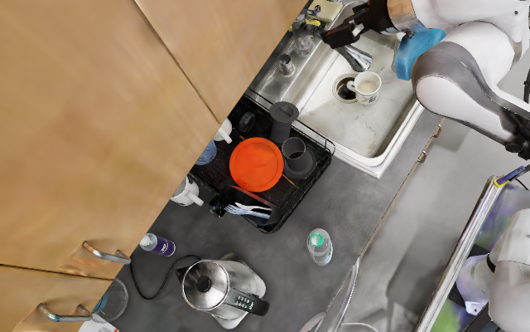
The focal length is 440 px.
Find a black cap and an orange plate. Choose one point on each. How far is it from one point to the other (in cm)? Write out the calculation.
Black cap: pixel (246, 124), depth ≈ 129.1 cm
Orange plate: pixel (265, 163), depth ≈ 125.4 cm
Offset in the image plane ≈ 12.6 cm
Depth offset = 129.1 - 125.4 = 3.7 cm
Straight-line distance = sqrt(offset in the image plane^2 + depth offset^2) = sqrt(12.6^2 + 3.7^2) = 13.1 cm
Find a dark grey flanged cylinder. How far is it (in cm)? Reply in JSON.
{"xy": [281, 134], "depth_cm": 123.7}
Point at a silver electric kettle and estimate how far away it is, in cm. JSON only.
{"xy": [217, 295], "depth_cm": 100.6}
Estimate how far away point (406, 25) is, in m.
0.647
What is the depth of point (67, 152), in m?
0.534
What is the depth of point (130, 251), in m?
0.781
